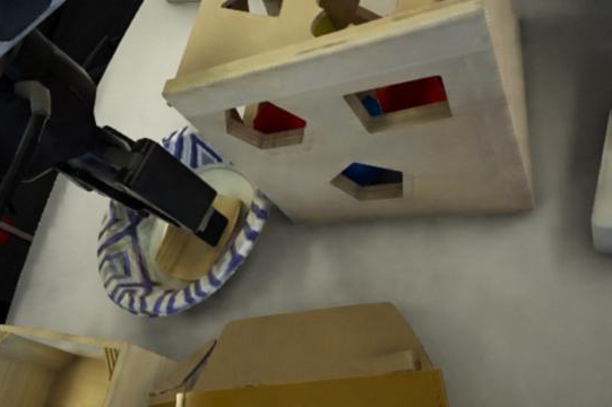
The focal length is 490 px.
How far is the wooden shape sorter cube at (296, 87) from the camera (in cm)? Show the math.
Actual size ≈ 16.8 cm
Opposite edges: (161, 95), (523, 74)
Size in the image = √((523 − 161)² + (95 − 74)²) = 363 px
Distance = focal length × actual size ÷ size in the image = 490 × 16.8 ÷ 363 = 22.7 cm
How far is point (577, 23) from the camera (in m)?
0.294
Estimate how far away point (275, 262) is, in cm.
32.4
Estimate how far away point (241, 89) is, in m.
0.214
